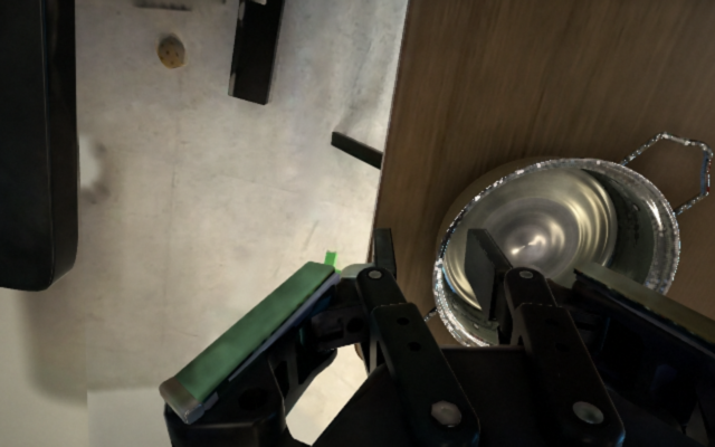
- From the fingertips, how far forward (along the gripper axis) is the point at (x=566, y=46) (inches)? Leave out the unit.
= 0.8
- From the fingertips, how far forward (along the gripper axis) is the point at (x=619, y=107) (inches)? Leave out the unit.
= 0.8
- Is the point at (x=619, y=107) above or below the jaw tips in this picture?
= above
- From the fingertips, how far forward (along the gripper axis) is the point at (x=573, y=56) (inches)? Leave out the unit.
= 0.8
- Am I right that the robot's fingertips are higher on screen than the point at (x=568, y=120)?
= no
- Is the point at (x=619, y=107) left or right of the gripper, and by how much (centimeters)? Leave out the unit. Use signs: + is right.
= 8.0
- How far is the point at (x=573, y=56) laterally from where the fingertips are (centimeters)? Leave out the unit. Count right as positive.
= 5.7
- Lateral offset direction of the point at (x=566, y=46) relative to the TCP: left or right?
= right
